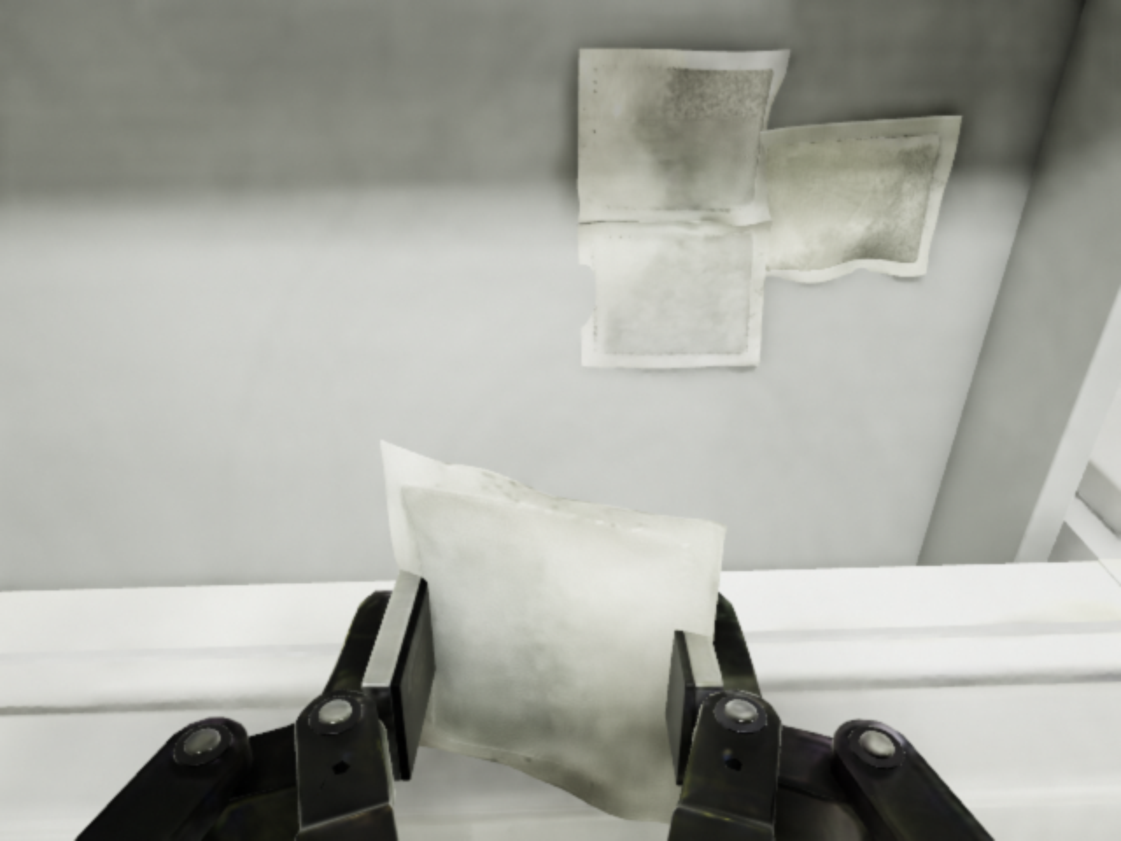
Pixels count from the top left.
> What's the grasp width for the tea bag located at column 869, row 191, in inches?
about 2.6 in
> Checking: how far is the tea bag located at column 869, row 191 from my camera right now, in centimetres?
about 30.0 cm
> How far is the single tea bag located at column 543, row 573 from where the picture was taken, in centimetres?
about 13.6 cm
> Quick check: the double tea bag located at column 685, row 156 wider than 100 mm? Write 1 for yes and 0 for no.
0
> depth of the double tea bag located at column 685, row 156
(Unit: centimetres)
about 29.0 cm
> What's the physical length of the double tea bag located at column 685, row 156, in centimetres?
about 12.5 cm
